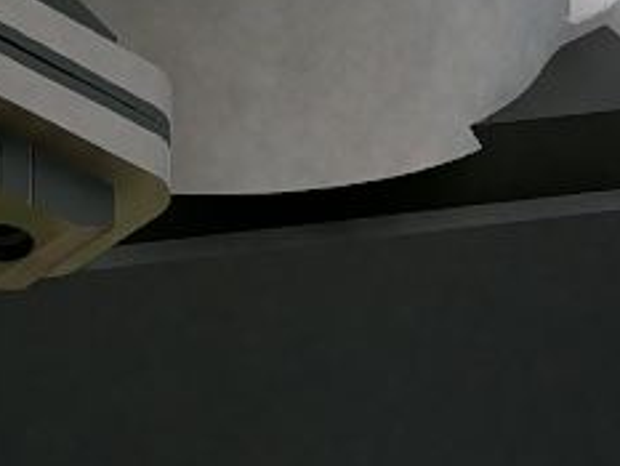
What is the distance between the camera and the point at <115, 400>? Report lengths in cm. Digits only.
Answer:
96.6
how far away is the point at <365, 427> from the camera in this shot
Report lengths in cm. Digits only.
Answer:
98.8
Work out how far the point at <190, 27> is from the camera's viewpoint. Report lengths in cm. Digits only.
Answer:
95.4
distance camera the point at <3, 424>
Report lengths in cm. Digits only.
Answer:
96.0
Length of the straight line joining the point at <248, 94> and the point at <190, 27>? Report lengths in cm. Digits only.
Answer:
1.7
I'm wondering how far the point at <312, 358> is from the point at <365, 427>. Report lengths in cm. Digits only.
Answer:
2.0
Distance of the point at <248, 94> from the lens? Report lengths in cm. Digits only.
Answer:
95.7
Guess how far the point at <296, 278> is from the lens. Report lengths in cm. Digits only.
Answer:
97.0
